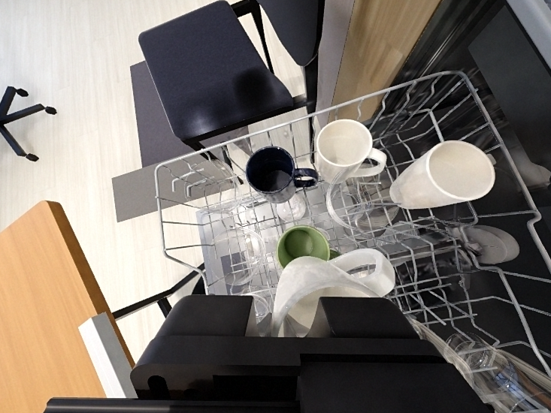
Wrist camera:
Question: Where along the depth axis is the dark blue cup at pixel (272,176), counting from the camera (centimeters)? Reply in plain English.
Answer: The dark blue cup at pixel (272,176) lies at roughly 40.5 cm from the camera.

Question: Where along the depth axis is the dishwasher rack at pixel (482,248), counting from the camera (centimeters)? Reply in plain English.
Answer: The dishwasher rack at pixel (482,248) lies at roughly 29.5 cm from the camera.

Question: Where along the depth axis is the tall white cup at pixel (447,164), counting from the camera (centimeters)? Reply in plain English.
Answer: The tall white cup at pixel (447,164) lies at roughly 29.2 cm from the camera.

Question: Where along the depth axis is the point at (355,122), counting from the camera (centimeters)? Reply in plain English.
Answer: The point at (355,122) lies at roughly 29.0 cm from the camera.

Question: Where along the depth axis is the point at (293,143), counting from the camera (centimeters)? Reply in plain English.
Answer: The point at (293,143) lies at roughly 33.8 cm from the camera.

Question: Where along the depth axis is the point at (132,365), counting from the camera (centimeters)? Reply in plain English.
Answer: The point at (132,365) lies at roughly 25.3 cm from the camera.

Question: how far away is the point at (449,143) from the camera in this shot
Answer in centimeters. Reply in plain English.
Answer: The point at (449,143) appears at a camera distance of 25.5 cm.

